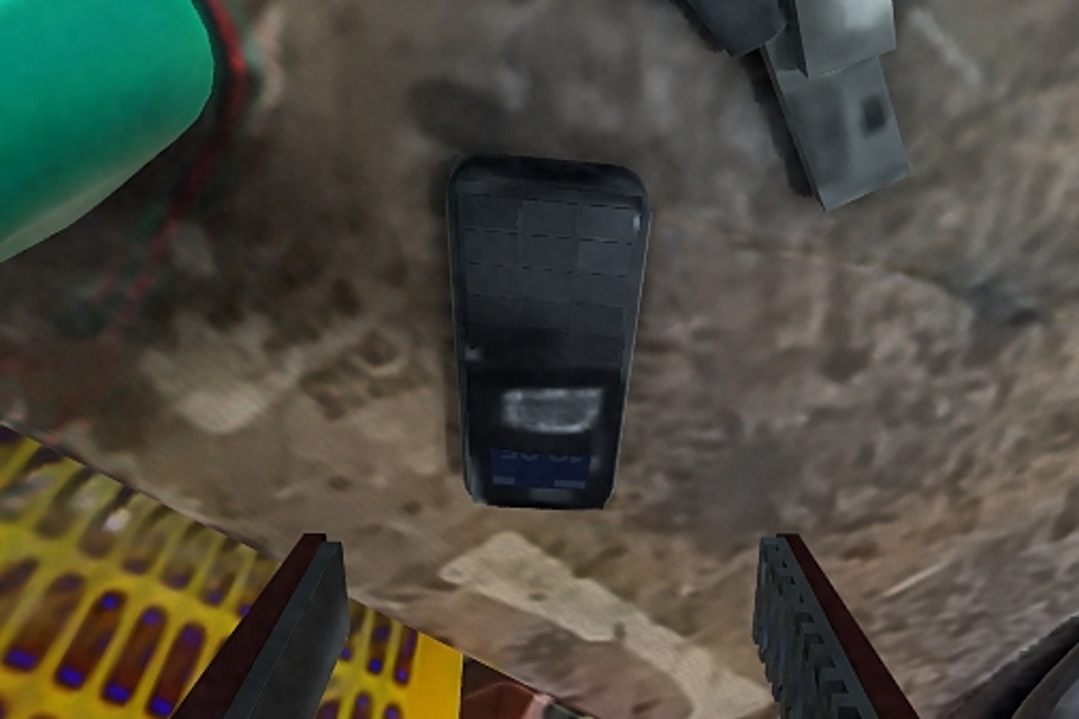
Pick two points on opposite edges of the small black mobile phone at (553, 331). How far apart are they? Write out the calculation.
Real size ≈ 4.7 cm
Edges: (454, 331), (635, 331)
Size in the image = 635 − 454 = 181 px
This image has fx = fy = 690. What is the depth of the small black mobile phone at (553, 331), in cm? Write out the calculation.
Depth = focal length × real size / size in the image = 690 × 4.7 / 181 = 17.9 cm
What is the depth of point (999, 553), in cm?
26.0
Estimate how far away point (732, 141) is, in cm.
16.2
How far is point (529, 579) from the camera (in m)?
0.263
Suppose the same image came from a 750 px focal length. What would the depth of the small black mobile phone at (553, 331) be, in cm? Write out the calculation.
Depth = focal length × real size / size in the image = 750 × 4.7 / 181 = 19.5 cm
